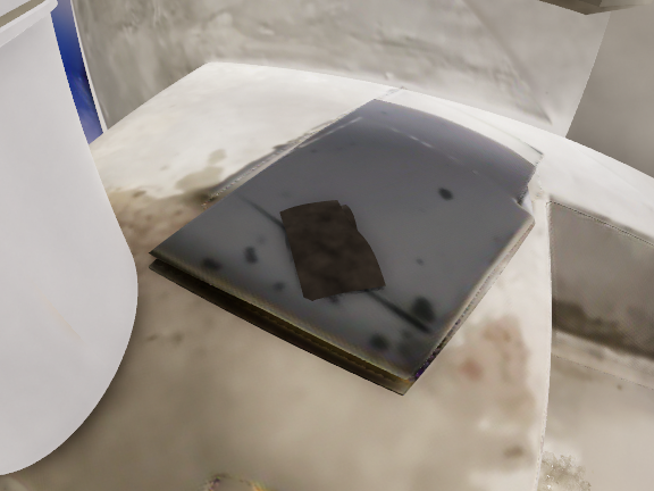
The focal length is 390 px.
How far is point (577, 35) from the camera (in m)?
0.232
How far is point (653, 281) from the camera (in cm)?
23.8
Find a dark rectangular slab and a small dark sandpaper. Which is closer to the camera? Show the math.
Dark rectangular slab: pixel (401, 188), depth ≈ 22.4 cm
Small dark sandpaper: pixel (329, 249), depth ≈ 17.9 cm
Depths: 17.9 < 22.4
Closer to the camera: small dark sandpaper
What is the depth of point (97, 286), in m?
0.128
